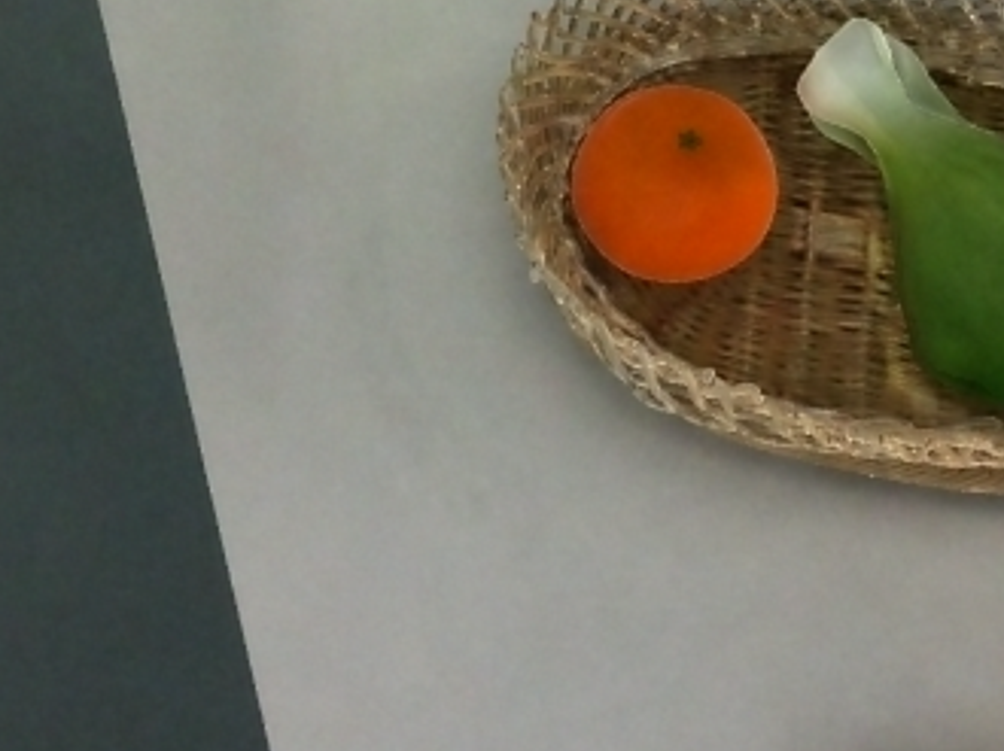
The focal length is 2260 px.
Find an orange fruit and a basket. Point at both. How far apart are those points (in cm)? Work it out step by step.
Orange fruit: at (649, 205), depth ≈ 83.5 cm
Basket: at (819, 332), depth ≈ 86.9 cm
Gap in the image plane ≈ 8.4 cm
Depth gap = 86.9 - 83.5 = 3.4 cm
Total distance = √(gap in the image plane² + depth gap²) = √(8.4² + 3.4²) = 9.1 cm
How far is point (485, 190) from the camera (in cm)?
91.4
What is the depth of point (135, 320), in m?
1.734
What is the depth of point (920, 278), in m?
0.851
